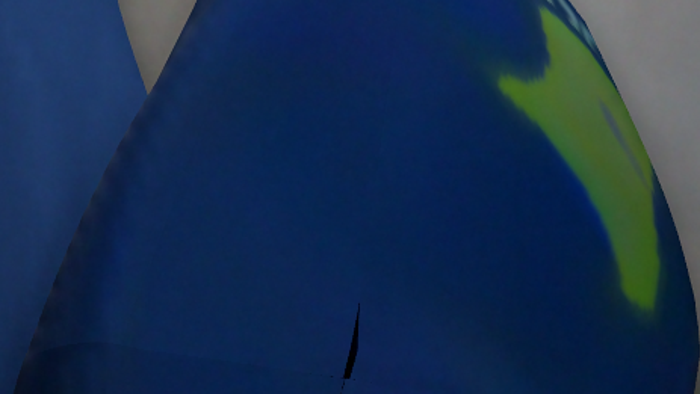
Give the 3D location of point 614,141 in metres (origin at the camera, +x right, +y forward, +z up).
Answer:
(0.088, 0.281, 0.019)

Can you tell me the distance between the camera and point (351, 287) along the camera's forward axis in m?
0.21

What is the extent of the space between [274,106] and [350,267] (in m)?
0.06

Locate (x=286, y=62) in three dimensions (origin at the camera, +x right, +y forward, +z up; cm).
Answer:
(-1.8, 24.6, 3.8)

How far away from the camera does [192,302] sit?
0.20m

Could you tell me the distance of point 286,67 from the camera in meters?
0.24

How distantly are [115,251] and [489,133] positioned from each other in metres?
0.11

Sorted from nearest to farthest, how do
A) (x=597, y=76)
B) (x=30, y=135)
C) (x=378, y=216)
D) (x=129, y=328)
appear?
1. (x=129, y=328)
2. (x=378, y=216)
3. (x=30, y=135)
4. (x=597, y=76)

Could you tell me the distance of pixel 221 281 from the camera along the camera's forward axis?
20.5cm

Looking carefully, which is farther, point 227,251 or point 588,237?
point 588,237

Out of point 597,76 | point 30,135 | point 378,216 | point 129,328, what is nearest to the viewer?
point 129,328

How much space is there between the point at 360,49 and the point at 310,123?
2.9 centimetres

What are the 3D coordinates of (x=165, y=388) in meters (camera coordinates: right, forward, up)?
(-0.040, 0.187, -0.042)

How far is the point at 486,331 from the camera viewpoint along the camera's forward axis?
0.719 ft

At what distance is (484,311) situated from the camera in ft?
0.73

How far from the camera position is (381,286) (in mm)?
209

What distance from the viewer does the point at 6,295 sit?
247 millimetres

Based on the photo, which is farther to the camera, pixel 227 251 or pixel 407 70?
pixel 407 70

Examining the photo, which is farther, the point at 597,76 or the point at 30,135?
the point at 597,76

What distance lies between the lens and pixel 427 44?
25.1cm

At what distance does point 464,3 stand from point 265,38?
0.212 ft

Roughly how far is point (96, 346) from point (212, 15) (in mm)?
121
